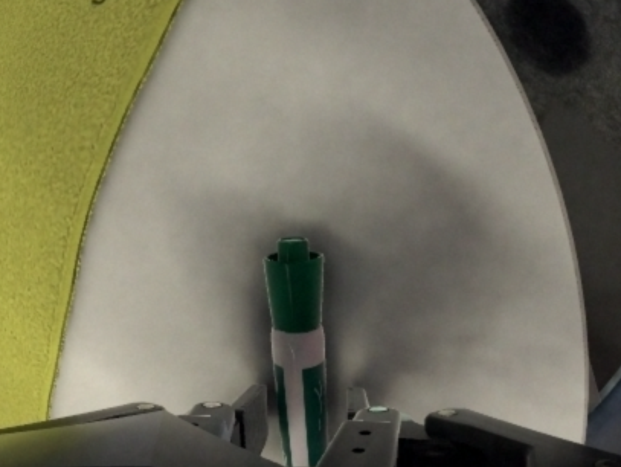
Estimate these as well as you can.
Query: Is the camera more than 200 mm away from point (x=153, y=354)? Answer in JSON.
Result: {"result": false}
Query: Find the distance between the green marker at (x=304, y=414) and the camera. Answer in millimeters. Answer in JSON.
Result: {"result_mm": 128}
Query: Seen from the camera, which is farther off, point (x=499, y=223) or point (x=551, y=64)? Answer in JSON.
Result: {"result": "point (x=551, y=64)"}
